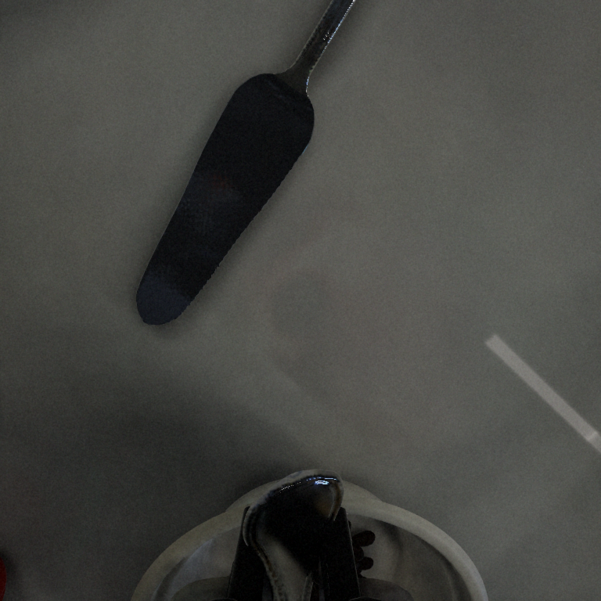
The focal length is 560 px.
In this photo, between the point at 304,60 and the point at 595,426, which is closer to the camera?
the point at 304,60

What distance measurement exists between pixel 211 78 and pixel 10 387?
166 mm

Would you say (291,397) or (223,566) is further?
(223,566)

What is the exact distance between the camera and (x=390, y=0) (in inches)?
7.99

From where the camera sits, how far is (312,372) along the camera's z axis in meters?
0.26

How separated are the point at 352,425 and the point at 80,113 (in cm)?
17.8

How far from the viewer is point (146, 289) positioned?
0.23 m

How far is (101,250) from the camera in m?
0.24

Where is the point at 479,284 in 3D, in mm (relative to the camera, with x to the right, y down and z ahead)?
(77, -7, 243)

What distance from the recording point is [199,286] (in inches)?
9.07

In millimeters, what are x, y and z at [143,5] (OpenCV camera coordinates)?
(-57, -106, 203)

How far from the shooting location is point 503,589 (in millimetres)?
307

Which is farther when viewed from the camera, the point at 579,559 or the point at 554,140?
the point at 579,559

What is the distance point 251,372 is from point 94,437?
0.08 metres

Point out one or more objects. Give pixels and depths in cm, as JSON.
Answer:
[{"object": "spoon", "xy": [301, 500], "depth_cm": 11.2}]

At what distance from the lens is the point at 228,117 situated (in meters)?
0.21

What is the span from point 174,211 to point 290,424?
0.11 meters

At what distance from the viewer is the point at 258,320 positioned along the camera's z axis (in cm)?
24.8
